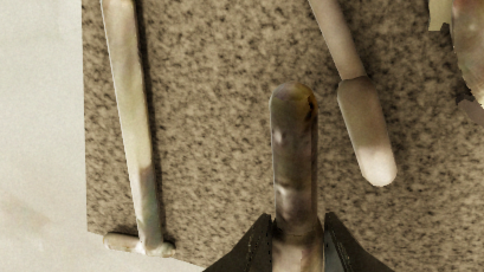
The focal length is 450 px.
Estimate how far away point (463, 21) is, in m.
0.143
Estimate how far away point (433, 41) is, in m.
0.160
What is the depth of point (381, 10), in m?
0.157
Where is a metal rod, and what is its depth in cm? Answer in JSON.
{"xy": [305, 235], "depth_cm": 13.4}
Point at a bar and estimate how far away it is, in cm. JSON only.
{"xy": [118, 24], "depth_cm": 16.5}
